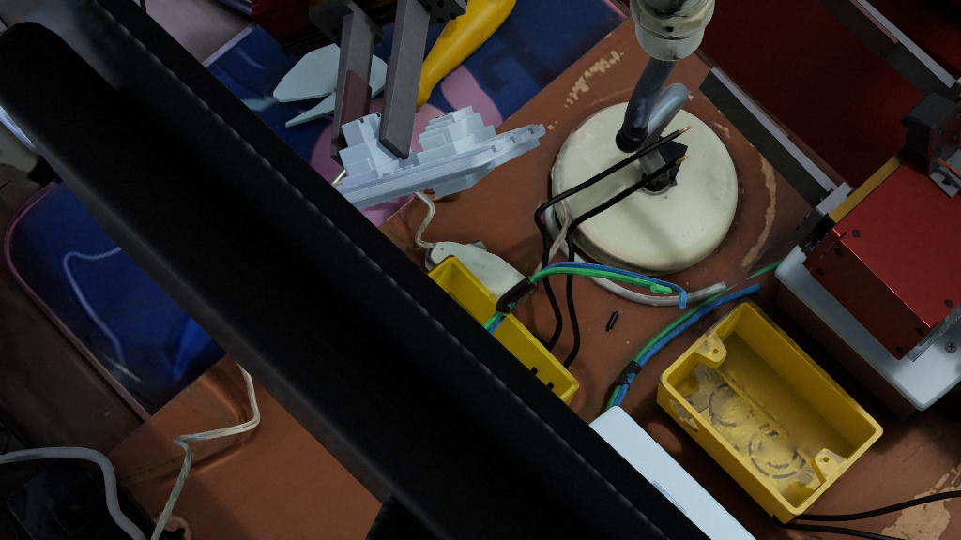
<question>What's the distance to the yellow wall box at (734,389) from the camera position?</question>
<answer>The image puts the yellow wall box at (734,389) at a depth of 1119 millimeters.</answer>
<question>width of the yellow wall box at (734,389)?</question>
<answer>The yellow wall box at (734,389) is approximately 109 millimeters in width.</answer>
